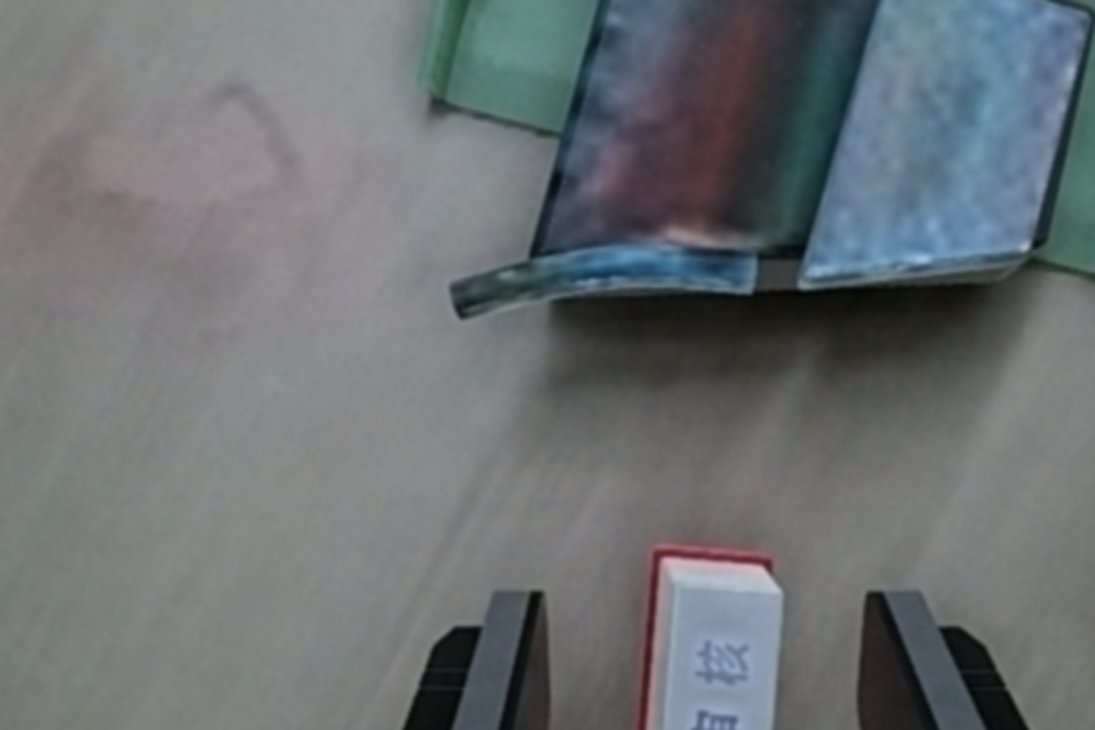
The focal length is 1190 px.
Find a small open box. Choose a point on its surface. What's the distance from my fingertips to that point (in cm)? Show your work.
Where the fingertips would meet: at (706, 667), depth ≈ 16.1 cm
Small open box: at (862, 109), depth ≈ 17.0 cm
Forward = object depth − fingertip depth = 17.0 − 16.1 = 0.9 cm
Right of the fingertips ≈ 2.3 cm
Down from the fingertips ≈ -7.9 cm
Distance = √(forward² + right² + down²) = √(0.9² + 2.3² + (-7.9)²) = 8.3 cm
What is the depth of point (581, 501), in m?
0.202
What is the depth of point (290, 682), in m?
0.202
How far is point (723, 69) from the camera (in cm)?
17.5
